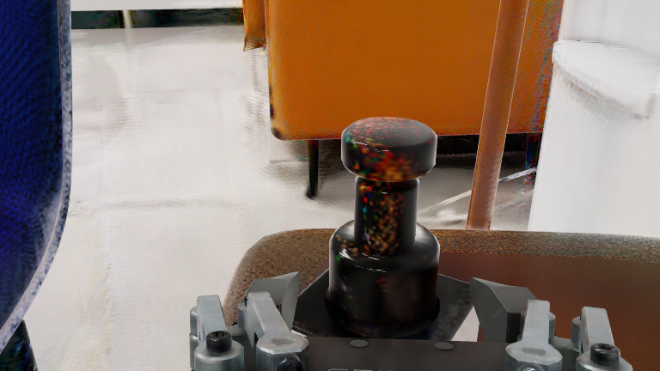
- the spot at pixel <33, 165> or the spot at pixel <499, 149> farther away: The spot at pixel <499, 149>
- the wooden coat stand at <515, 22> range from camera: 66.5 cm
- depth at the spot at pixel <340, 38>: 124.1 cm
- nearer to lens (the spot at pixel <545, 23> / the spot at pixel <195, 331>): The spot at pixel <195, 331>
